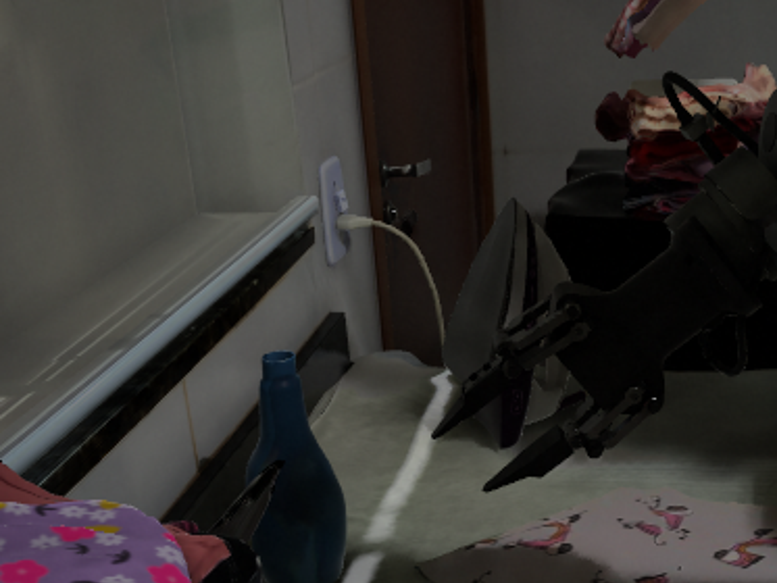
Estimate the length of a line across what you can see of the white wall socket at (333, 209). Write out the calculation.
Real size ≈ 12.0 cm
Edges: (328, 160), (339, 262)
Size in pixels = √((339 − 328)² + (262 − 160)²) = 103 px
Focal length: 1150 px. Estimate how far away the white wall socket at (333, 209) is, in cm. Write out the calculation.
Distance = focal length × real size ÷ size in pixels = 1150 × 12.0 ÷ 103 = 134.0 cm
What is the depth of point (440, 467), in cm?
116.1
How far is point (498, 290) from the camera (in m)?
1.144
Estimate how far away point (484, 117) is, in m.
2.385
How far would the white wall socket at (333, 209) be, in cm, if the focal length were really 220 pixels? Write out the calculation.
Distance = focal length × real size ÷ size in pixels = 220 × 12.0 ÷ 103 = 25.6 cm
